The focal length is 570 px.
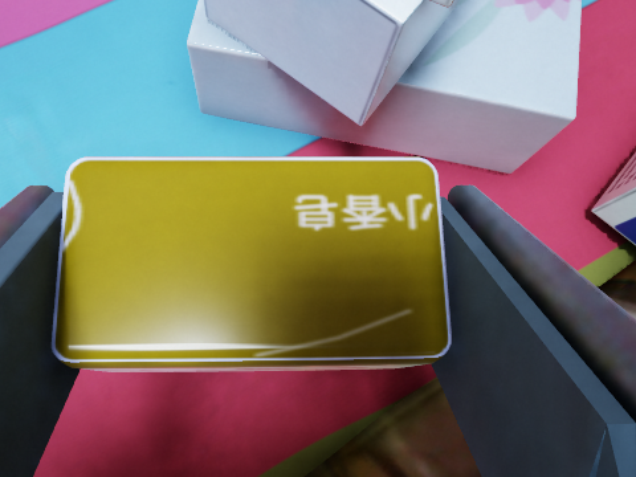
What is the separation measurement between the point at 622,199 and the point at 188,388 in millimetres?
113

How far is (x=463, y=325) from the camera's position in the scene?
64 mm

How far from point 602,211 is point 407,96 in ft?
0.209

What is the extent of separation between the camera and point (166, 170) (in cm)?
6.7

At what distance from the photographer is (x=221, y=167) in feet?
0.224

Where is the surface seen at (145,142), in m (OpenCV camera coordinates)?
(-0.045, -0.025, 0.145)

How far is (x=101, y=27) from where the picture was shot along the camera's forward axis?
0.501 ft

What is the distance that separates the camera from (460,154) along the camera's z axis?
5.79 inches

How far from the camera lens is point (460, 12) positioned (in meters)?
0.126

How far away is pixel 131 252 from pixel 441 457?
8.5 cm

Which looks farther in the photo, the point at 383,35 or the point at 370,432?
the point at 370,432

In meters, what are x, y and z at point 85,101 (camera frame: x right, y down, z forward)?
(-0.062, -0.036, 0.146)

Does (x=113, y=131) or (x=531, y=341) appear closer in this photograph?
(x=531, y=341)

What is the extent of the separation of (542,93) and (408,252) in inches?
2.90

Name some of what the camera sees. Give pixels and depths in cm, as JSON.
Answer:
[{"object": "small mustard-yellow pack", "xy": [308, 236], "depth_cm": 6.7}]

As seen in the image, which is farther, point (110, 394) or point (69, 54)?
point (69, 54)

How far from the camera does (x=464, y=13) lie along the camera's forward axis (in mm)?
126

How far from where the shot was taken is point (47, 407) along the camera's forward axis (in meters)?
0.060
